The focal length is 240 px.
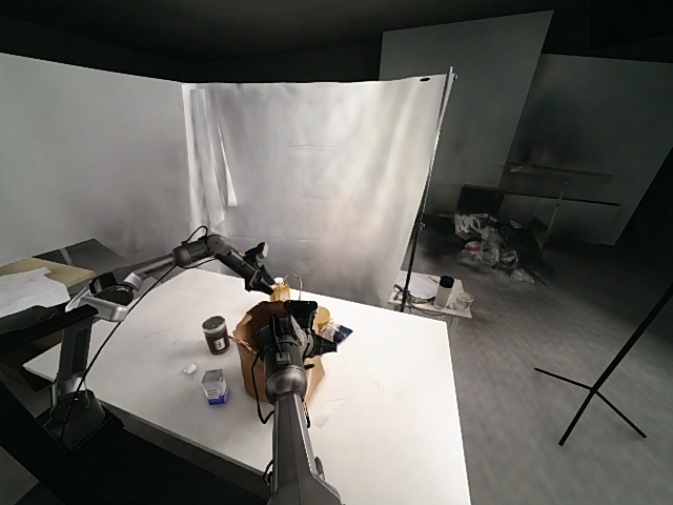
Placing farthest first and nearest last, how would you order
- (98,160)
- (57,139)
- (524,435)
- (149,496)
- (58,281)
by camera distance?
(524,435), (58,281), (98,160), (57,139), (149,496)

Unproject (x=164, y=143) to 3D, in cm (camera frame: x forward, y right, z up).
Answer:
(126.7, -90.3, 57.2)

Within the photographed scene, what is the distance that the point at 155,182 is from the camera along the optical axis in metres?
1.284

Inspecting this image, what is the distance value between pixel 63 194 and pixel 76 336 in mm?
847

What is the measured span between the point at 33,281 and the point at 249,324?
137.3 cm

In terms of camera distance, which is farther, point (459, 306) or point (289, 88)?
point (459, 306)

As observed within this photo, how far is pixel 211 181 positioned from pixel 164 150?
26.0 centimetres

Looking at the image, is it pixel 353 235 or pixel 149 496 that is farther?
pixel 353 235

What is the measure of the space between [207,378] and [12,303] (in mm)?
1163

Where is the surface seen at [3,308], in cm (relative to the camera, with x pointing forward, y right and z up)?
(105.5, -145.5, -24.6)

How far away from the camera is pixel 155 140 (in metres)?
1.236

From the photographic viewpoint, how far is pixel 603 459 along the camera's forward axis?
1.253 m

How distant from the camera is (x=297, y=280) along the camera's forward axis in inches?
64.72

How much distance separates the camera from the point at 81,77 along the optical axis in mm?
986

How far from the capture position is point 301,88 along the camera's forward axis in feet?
3.900

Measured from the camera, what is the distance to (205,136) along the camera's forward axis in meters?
1.372

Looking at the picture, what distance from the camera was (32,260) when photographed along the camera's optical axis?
1446 millimetres

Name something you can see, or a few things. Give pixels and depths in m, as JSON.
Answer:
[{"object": "dark can", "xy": [216, 344], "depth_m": 0.847}, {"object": "white flask", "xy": [447, 283], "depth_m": 1.293}, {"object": "small white box", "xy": [216, 394], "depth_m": 0.691}]
